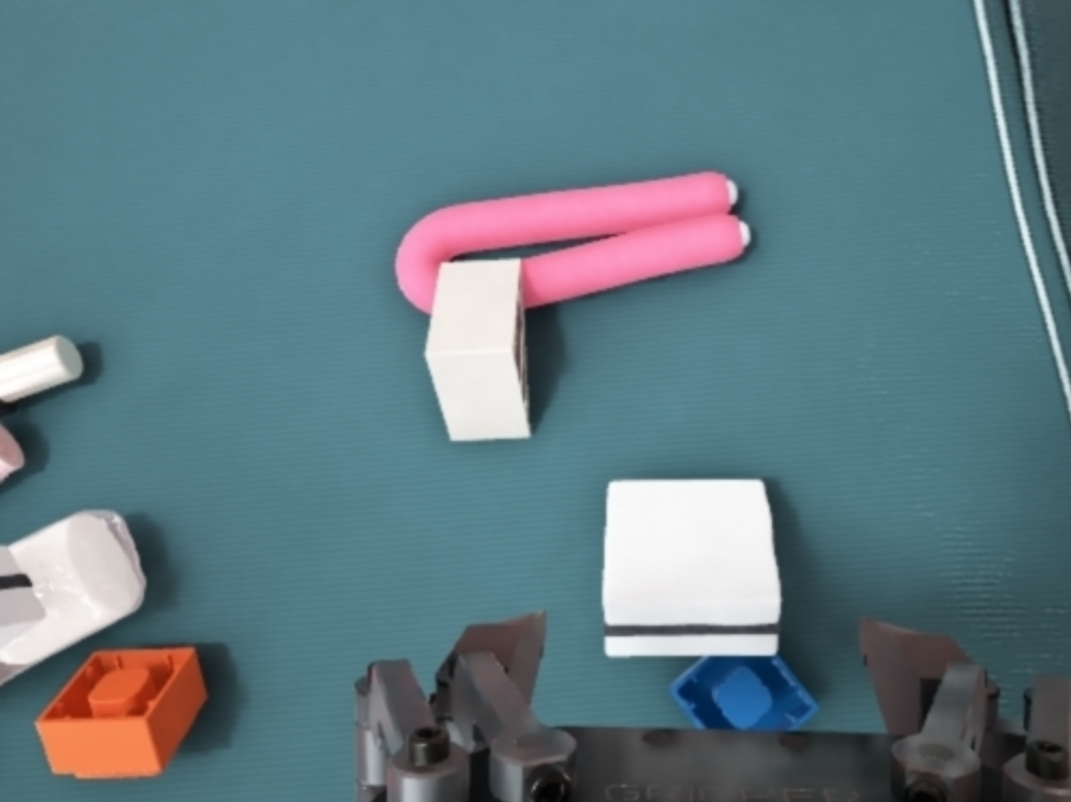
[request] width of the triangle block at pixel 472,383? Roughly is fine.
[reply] 3 cm
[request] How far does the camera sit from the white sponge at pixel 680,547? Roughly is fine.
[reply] 28 cm
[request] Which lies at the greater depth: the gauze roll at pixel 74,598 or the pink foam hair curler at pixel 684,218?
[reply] the pink foam hair curler
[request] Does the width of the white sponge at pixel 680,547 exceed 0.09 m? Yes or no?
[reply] no
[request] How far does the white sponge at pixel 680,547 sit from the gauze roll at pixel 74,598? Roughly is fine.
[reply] 18 cm
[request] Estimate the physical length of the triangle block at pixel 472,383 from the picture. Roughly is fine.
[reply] 6 cm
